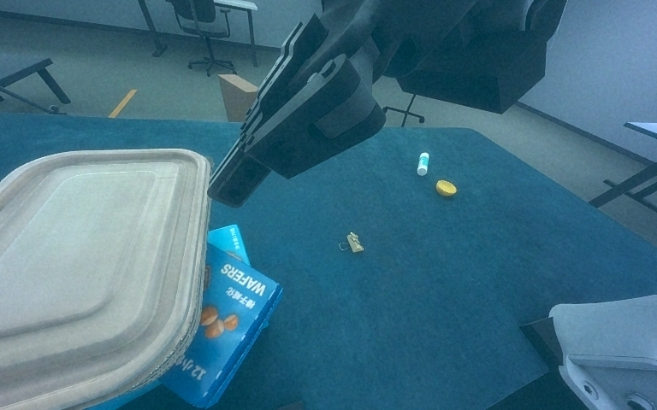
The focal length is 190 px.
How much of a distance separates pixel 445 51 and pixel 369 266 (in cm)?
28.1

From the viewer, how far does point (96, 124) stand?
1.486ft

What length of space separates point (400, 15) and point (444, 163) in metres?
0.62

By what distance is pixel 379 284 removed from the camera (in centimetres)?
29.9

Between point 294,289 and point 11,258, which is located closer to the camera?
point 11,258

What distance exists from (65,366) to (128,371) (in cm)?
3.1

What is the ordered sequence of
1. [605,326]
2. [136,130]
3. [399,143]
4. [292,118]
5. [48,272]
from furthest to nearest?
[399,143], [136,130], [605,326], [48,272], [292,118]

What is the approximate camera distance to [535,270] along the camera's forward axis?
1.206ft

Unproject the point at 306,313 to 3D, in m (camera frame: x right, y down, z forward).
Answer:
(-0.029, 0.147, 0.257)

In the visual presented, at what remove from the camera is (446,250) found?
365mm

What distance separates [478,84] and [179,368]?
0.26 metres

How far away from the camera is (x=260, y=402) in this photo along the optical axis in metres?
0.20

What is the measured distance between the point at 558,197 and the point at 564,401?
552mm

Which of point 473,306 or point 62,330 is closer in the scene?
point 62,330

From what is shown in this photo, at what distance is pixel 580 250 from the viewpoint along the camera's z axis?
42.5 centimetres

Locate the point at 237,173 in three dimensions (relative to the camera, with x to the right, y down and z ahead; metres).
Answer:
(-0.051, -0.017, 0.107)

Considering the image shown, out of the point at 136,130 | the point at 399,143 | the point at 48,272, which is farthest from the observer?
the point at 399,143

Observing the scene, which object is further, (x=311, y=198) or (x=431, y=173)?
(x=431, y=173)

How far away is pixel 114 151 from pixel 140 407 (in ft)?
0.79

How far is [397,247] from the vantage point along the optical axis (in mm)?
353

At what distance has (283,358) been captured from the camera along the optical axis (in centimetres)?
22.2

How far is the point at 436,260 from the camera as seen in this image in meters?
0.35

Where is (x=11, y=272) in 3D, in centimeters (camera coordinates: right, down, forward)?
(-15.7, 3.3, 9.4)
